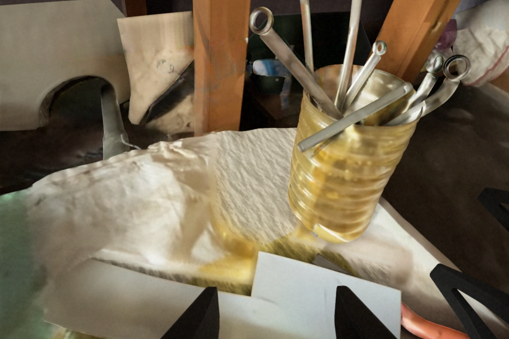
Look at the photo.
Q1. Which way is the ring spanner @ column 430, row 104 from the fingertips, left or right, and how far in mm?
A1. That's 117 millimeters right.

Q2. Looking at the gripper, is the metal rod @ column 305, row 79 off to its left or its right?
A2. That's right.

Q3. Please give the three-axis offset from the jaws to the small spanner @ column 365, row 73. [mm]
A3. Shift 78 millimeters right, 31 millimeters up and 223 millimeters forward.

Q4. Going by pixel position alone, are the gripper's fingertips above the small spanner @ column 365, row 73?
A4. No.

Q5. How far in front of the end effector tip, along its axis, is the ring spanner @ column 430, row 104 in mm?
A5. Around 177 millimeters forward.

